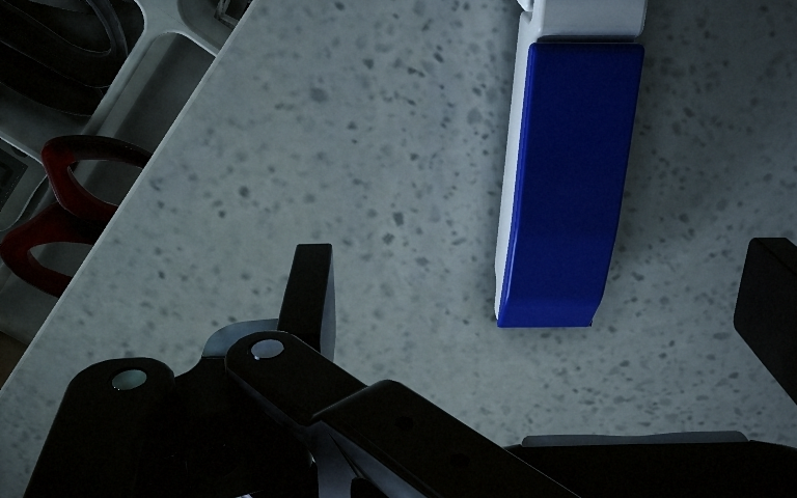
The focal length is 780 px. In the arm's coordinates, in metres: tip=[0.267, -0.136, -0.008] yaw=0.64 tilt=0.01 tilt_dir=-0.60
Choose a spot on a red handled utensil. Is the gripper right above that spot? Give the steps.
Red handled utensil: pixel (52, 224)
Where the gripper would land: (474, 136)
Error right in the picture: about -0.185 m
Error up in the picture: about -0.073 m
Picture right, in the arm's axes = (cos(yaw), sin(yaw)) = (cos(0.64), sin(0.64)) = (0.802, 0.597)
Picture up, in the arm's axes = (-sin(yaw), cos(yaw)) = (-0.597, 0.802)
Move = error right * picture right + error up * picture up = -0.185 * (0.802, 0.597) + (-0.073) * (-0.597, 0.802) = (-0.105, -0.169) m
New position = tip + move = (0.267, -0.136) + (-0.105, -0.169) = (0.162, -0.305) m
Length of the move = sqrt((-0.105)^2 + (-0.169)^2) = 0.199 m
Lined up (within 0.02 m)? 0.199 >= 0.02, so no
